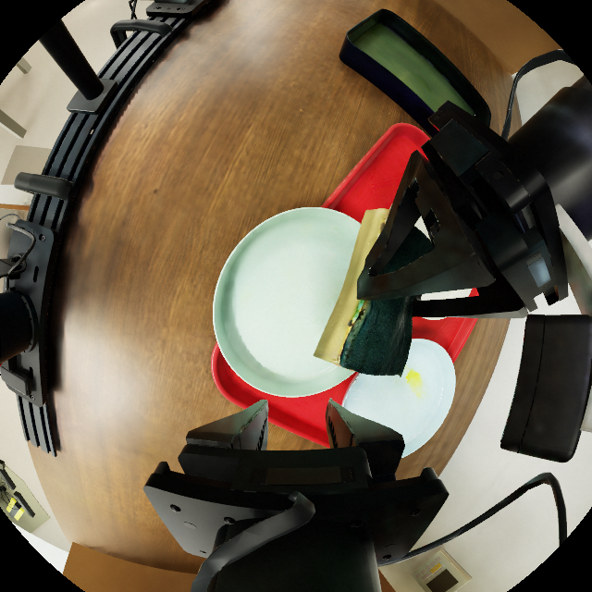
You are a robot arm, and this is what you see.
What's the depth of the point at (x=56, y=172) in this frame? Answer in cm.
Answer: The point at (x=56, y=172) sits about 15.1 centimeters away.
What's the depth of the point at (x=484, y=219) in this frame? Answer in cm.
Answer: The point at (x=484, y=219) sits about 6.9 centimeters away.
What's the depth of the point at (x=70, y=345) in this frame? Answer in cm.
Answer: The point at (x=70, y=345) sits about 19.1 centimeters away.
What's the depth of the point at (x=222, y=108) in this frame? Answer in cm.
Answer: The point at (x=222, y=108) sits about 20.6 centimeters away.
What's the depth of the point at (x=250, y=218) in this frame? Answer in cm.
Answer: The point at (x=250, y=218) sits about 23.3 centimeters away.
What's the depth of the point at (x=242, y=169) in this frame? Answer in cm.
Answer: The point at (x=242, y=169) sits about 22.4 centimeters away.
35 centimeters: is the point at (x=226, y=213) farther than that from the camera?
Answer: no
